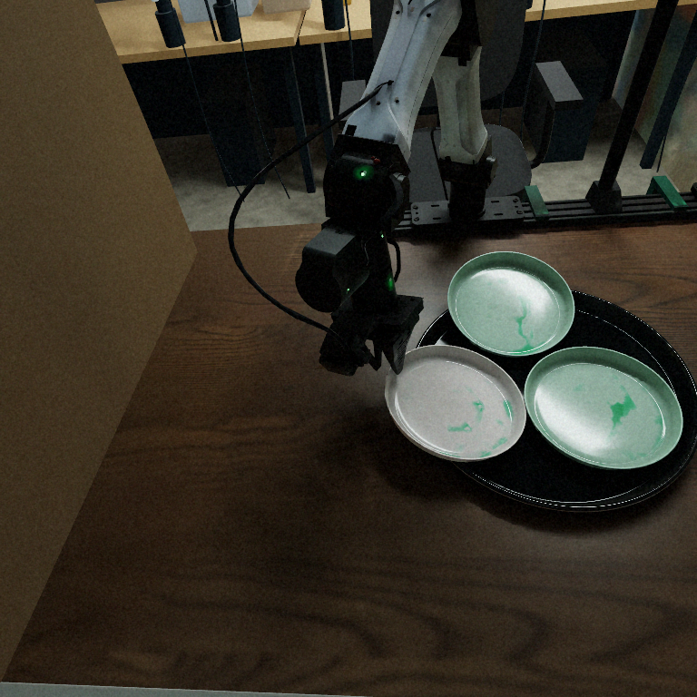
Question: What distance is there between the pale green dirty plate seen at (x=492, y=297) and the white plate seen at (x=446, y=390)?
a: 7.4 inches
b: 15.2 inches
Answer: a

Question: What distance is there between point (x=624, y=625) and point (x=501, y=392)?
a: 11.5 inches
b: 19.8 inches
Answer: a

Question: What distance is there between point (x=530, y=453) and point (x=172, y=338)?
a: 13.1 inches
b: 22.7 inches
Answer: b

